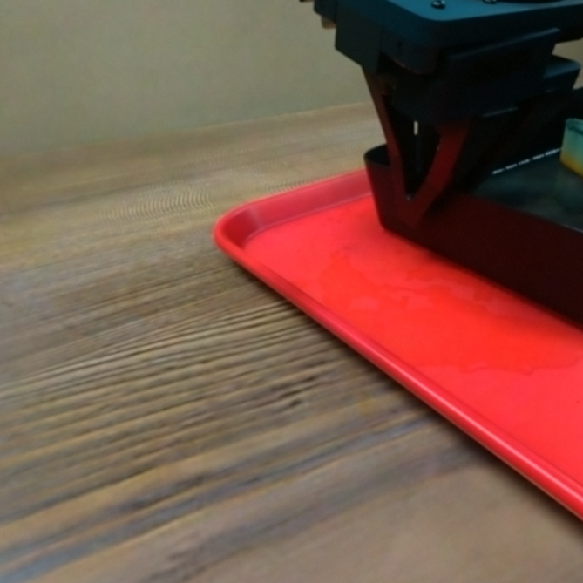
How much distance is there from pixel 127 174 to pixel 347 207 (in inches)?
10.06

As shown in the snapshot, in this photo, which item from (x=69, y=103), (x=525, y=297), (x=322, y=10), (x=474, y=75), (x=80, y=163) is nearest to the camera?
(x=474, y=75)

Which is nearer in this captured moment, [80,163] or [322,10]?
[322,10]

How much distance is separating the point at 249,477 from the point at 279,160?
36.6 cm

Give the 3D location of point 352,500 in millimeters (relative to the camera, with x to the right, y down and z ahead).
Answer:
(17, 59, 123)

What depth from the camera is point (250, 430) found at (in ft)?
0.49

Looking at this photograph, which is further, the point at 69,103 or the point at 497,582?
the point at 69,103

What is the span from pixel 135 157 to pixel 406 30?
0.46 metres

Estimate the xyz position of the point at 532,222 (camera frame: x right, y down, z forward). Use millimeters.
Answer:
(90, -25, 160)

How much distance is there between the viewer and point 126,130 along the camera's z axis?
0.62m

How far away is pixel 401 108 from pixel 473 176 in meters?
0.06

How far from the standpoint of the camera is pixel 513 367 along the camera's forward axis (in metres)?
0.16

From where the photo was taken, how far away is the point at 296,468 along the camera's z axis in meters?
0.14

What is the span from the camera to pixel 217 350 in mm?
191

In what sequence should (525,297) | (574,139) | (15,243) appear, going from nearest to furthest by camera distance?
(525,297), (574,139), (15,243)

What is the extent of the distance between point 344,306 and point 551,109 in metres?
0.11

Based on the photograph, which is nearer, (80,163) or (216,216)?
(216,216)

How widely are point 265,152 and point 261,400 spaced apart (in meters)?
0.38

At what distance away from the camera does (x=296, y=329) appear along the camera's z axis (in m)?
0.20

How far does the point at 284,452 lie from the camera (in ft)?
0.46

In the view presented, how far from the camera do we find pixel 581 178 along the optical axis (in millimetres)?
279

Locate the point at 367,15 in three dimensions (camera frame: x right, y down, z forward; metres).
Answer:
(0.023, -0.082, 0.132)

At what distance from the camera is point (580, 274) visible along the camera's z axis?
0.500ft
